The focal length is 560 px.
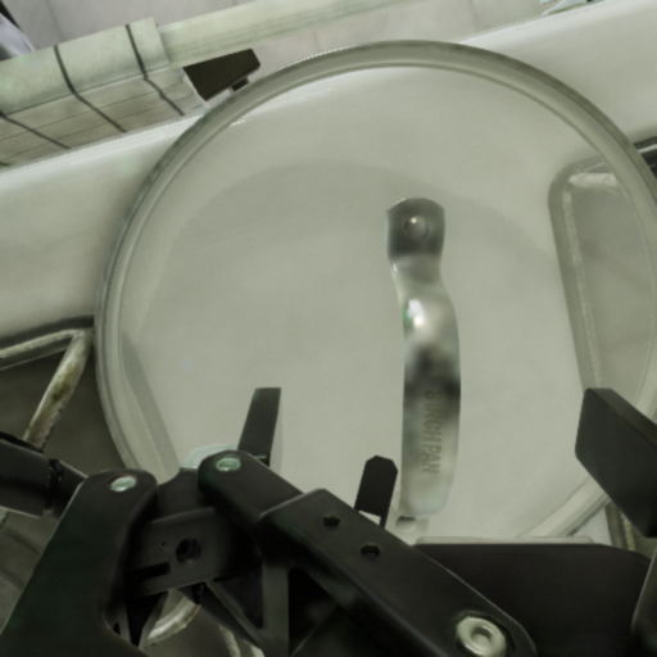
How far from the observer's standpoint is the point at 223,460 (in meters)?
0.109

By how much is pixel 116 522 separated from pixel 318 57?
5.43 inches

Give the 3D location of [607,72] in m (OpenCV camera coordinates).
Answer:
(0.104, -0.095, 0.209)

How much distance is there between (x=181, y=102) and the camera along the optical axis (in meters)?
0.383

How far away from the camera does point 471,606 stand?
0.071 metres

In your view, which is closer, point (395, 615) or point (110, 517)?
point (395, 615)

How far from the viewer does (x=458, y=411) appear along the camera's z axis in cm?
15.1

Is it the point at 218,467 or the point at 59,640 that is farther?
the point at 218,467

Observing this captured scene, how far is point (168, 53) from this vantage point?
0.315 m

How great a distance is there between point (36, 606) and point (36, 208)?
147 mm

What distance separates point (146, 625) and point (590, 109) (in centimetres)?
18.3

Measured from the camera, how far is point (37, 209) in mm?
186

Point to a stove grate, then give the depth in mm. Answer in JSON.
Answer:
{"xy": [57, 393], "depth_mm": 171}

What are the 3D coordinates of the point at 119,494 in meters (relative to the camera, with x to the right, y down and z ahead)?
(-0.036, 0.029, 0.099)

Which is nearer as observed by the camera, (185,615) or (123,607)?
(123,607)

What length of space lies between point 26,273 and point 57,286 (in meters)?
0.010

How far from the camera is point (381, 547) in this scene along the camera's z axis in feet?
0.263

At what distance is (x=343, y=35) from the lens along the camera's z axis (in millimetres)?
1048
